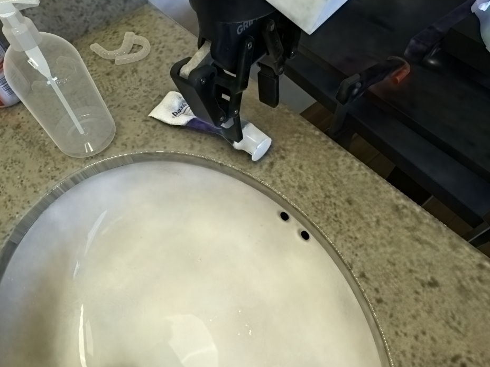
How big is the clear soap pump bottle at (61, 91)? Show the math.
True span: about 12.9 cm
Edges: (28, 50), (106, 147)
Span in pixels = sqrt((106 - 28)^2 + (147 - 50)^2) = 124 px
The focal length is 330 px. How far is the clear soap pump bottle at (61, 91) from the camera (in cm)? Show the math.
Distance from the camera = focal length * true span / span in pixels = 330 * 12.9 / 124 = 34.3 cm
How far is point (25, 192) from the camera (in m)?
0.38
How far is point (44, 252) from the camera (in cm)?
41.0
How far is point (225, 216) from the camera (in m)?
0.44
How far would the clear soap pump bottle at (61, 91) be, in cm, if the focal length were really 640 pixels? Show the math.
Distance from the camera = focal length * true span / span in pixels = 640 * 12.9 / 124 = 66.6 cm
